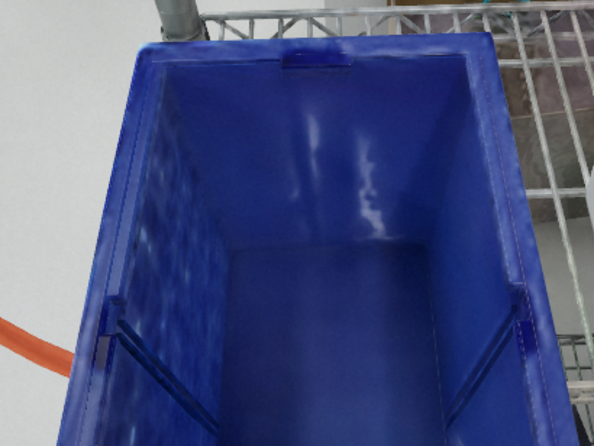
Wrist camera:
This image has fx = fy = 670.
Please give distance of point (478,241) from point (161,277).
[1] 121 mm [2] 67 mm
1
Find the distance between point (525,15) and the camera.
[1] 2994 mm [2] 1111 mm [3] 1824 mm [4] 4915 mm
2
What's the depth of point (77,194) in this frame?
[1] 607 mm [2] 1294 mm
2
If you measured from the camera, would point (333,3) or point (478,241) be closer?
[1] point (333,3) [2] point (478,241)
2
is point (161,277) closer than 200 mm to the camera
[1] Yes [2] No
2
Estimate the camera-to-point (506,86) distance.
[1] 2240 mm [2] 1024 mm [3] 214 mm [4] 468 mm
2
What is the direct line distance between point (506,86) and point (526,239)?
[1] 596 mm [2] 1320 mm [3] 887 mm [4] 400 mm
3
